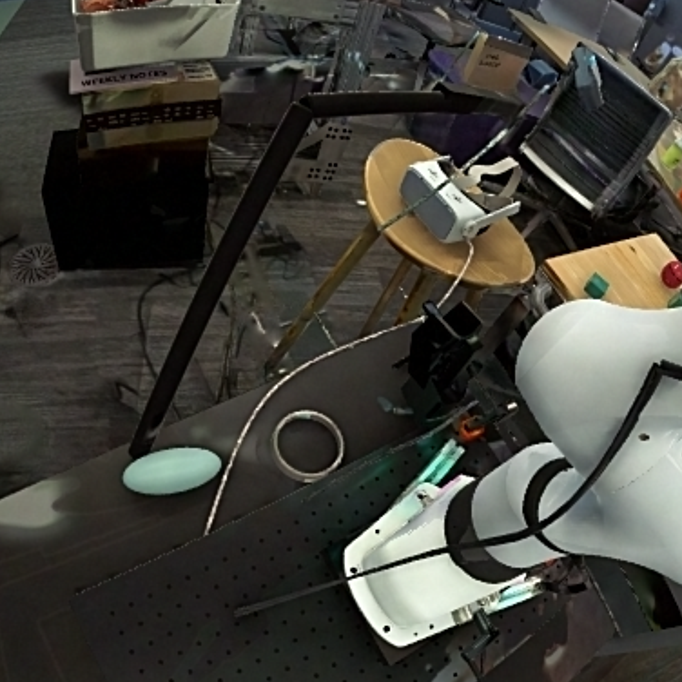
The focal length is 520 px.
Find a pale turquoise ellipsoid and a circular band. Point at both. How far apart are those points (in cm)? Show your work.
Pale turquoise ellipsoid: at (184, 463), depth: about 60.7 cm
Circular band: at (282, 465), depth: about 67.0 cm
Difference in the image plane: about 11.5 cm
Depth difference = 67.0 - 60.7 = 6.3 cm
Total distance = sqrt(difference in the image plane^2 + depth difference^2) = sqrt(11.5^2 + 6.3^2) = 13.1 cm
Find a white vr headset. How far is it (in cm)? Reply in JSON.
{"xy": [439, 213], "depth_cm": 85.4}
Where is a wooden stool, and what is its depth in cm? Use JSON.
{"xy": [381, 200], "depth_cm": 92.3}
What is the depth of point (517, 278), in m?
0.858
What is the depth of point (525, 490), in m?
0.421
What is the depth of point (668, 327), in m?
0.261
